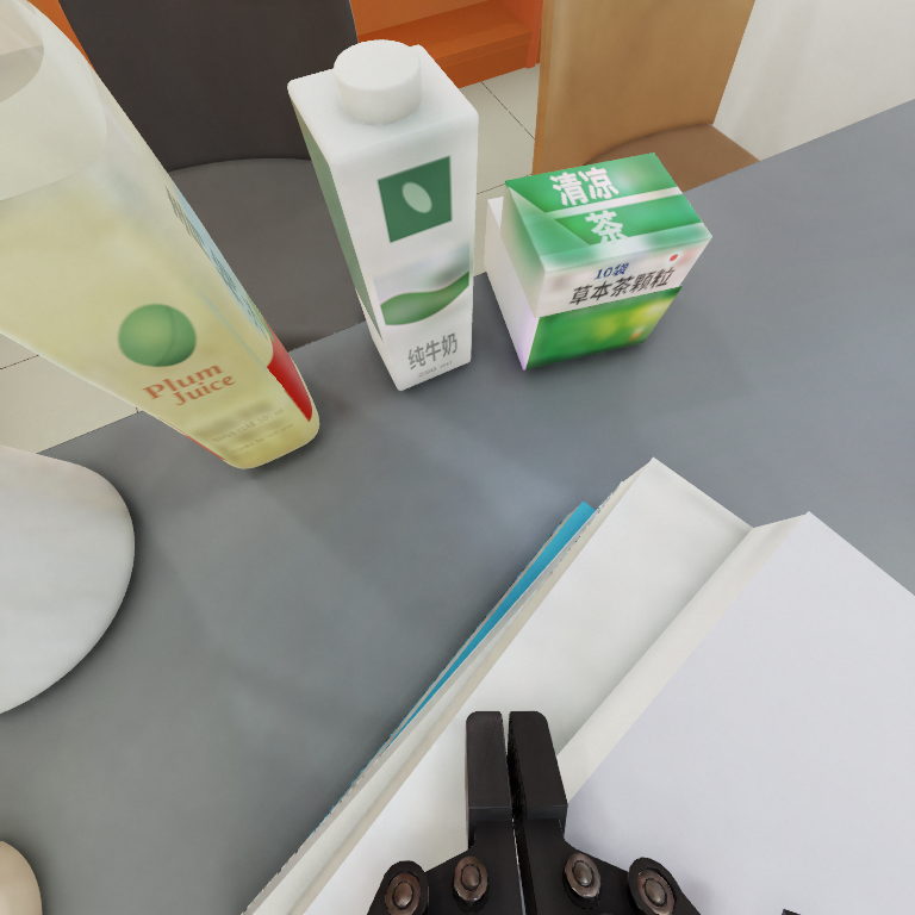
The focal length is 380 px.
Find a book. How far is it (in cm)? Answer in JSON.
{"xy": [281, 888], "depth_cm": 11.2}
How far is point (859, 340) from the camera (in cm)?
24.5
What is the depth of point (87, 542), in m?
0.177
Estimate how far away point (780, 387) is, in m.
0.233
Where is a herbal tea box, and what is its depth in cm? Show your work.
Position in the image: (629, 231)
Endpoints: (590, 164), (620, 298)
Size in the image = sqrt((620 - 590)^2 + (298 - 164)^2) = 137 px
Real size: about 6.8 cm
Distance from the camera = focal length * real size / size in the image = 380 * 6.8 / 137 = 18.9 cm
